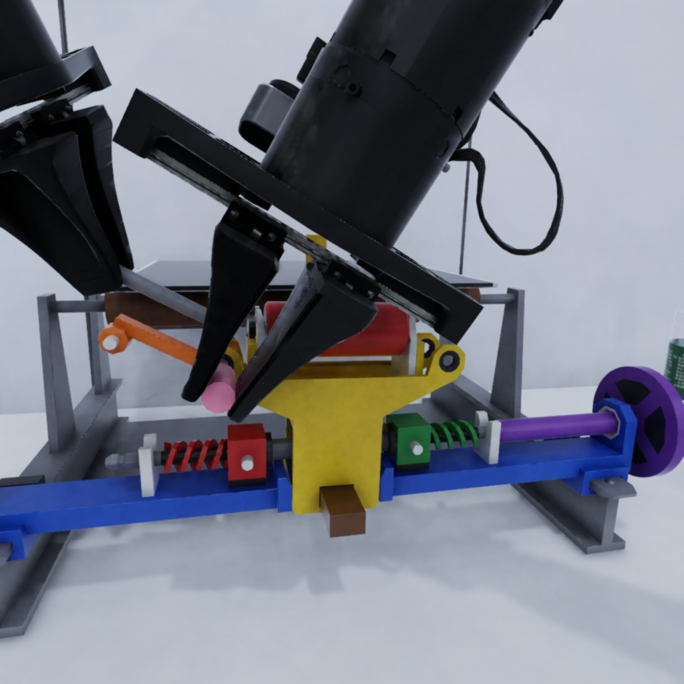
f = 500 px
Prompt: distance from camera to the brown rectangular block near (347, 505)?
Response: around 25.2 centimeters

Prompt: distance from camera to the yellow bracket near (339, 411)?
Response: around 26.4 centimeters

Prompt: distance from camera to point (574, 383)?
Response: around 64.4 centimeters

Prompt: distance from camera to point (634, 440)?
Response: around 32.7 centimeters

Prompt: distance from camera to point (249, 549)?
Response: around 31.2 centimeters

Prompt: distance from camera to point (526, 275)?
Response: around 59.8 centimeters

